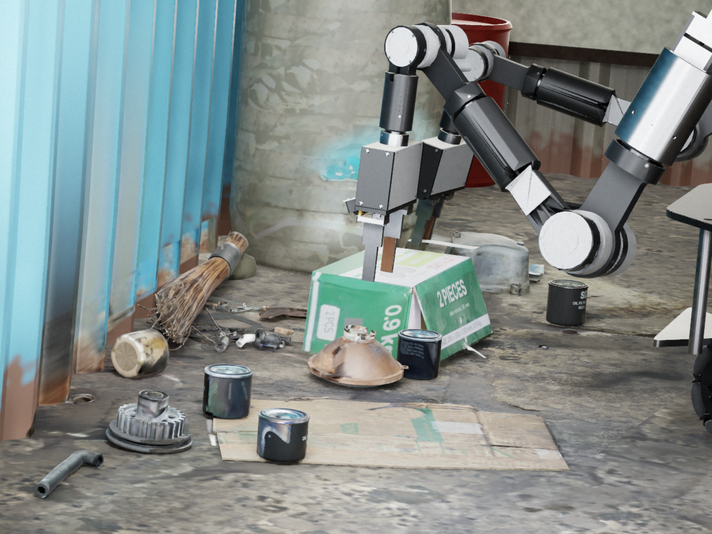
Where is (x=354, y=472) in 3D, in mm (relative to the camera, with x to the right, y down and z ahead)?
(-3, 267, 3560)

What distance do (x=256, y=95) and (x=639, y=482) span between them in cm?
149.3

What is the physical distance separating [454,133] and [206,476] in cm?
104.9

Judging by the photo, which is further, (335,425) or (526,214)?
(335,425)

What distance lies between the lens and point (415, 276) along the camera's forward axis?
4227 mm

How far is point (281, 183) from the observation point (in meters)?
4.854

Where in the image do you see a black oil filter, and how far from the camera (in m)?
(572, 302), 4.589 m

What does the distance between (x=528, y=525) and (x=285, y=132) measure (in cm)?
160.4

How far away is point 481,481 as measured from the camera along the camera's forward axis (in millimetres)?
3561

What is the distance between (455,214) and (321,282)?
4.843 ft

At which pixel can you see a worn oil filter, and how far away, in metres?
(132, 361), 3.972 metres

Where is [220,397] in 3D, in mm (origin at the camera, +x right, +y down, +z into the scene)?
(-186, 179, 3763)

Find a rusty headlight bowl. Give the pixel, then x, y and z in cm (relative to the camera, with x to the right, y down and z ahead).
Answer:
(349,354), at (-1.0, 12.9, 402.6)

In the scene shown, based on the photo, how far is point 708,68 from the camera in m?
3.426

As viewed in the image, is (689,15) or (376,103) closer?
(376,103)

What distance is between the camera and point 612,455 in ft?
12.305

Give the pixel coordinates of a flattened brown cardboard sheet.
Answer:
[425, 438]

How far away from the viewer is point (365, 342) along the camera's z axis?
4.043 m

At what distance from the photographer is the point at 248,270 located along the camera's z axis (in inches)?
189.04

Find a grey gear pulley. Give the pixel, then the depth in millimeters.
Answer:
(155, 428), 3578 millimeters

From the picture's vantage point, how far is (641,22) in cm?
623.6

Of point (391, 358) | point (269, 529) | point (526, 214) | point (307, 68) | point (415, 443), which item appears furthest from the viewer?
point (307, 68)
